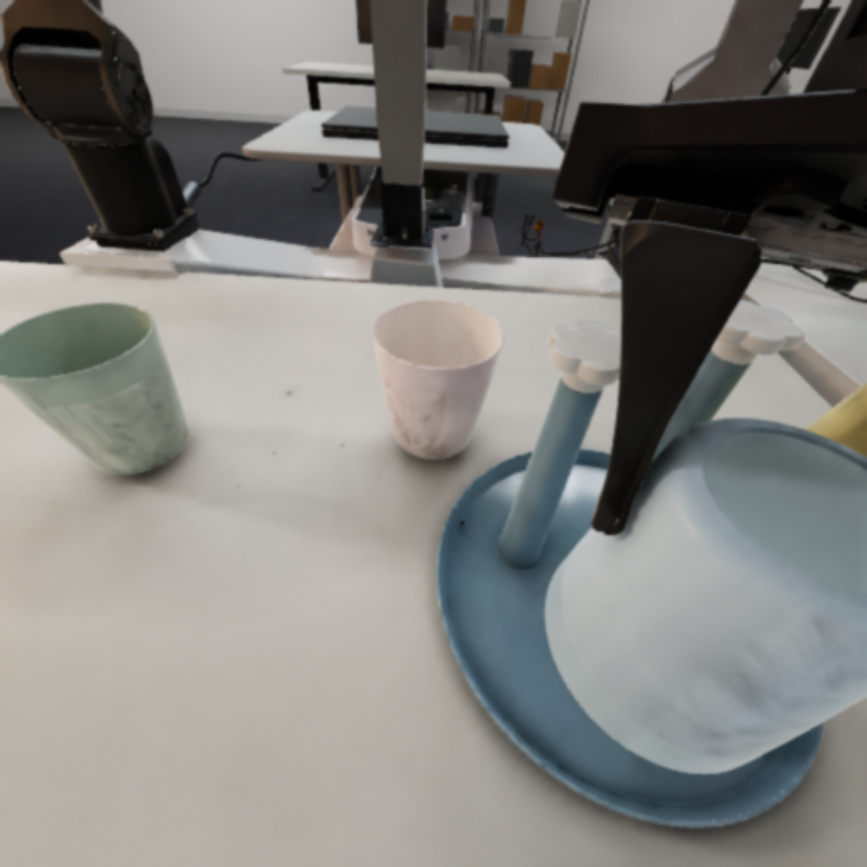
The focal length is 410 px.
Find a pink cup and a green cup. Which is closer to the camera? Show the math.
Pink cup: pixel (420, 381), depth ≈ 21.8 cm
Green cup: pixel (115, 351), depth ≈ 25.9 cm
Compare the depths: 21.8 < 25.9
Answer: pink cup
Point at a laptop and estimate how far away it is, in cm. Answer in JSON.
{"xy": [466, 132], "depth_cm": 69.0}
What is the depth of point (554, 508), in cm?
18.7
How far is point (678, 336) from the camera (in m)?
0.080
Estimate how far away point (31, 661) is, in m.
0.182
